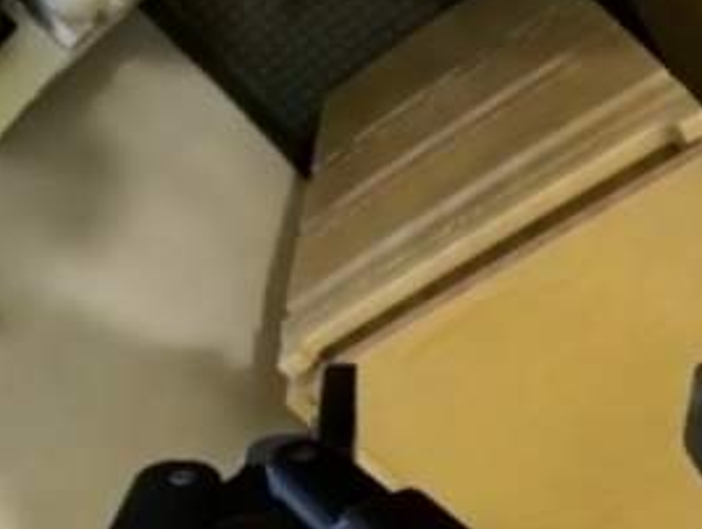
**Question:** How far is it from the spot at pixel (156, 493) over to the spot at pixel (9, 269)? [m] A rough figure will do.
**Answer:** 0.53m

**Question:** For the spot at pixel (516, 359) and the spot at pixel (156, 493), which is farther from the camera?
**Answer:** the spot at pixel (516, 359)

**Question:** How far does the camera sit from the spot at pixel (164, 106)? [m] A rough figure will do.
**Answer:** 0.94m

**Question:** How far into the scene is the spot at pixel (237, 364), counting from the camera? [m] A rough figure will do.
**Answer:** 0.77m

**Question:** the depth at the spot at pixel (535, 64)? [m] A rough figure will do.
**Answer:** 0.70m

**Question:** If I drew a straight line from the spot at pixel (535, 64) to the spot at pixel (164, 106), how long would it be? [m] A rough figure will do.
**Answer:** 0.48m

